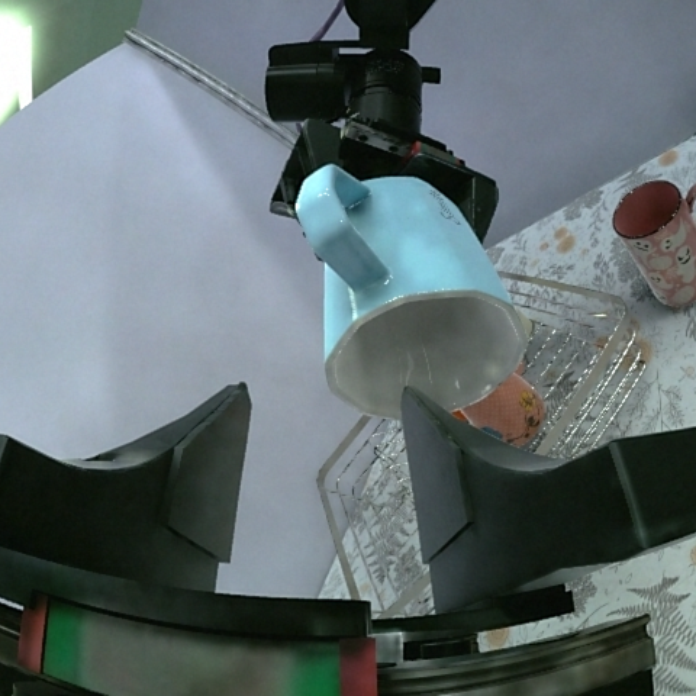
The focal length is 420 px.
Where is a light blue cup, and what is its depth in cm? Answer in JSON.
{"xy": [411, 242], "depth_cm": 15.2}
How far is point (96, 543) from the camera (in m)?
0.05
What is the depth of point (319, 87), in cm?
27.0
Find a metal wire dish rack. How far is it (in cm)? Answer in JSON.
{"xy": [553, 284], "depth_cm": 41.5}
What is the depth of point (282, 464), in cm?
64.7
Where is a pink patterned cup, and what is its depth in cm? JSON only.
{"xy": [654, 221], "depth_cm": 36.2}
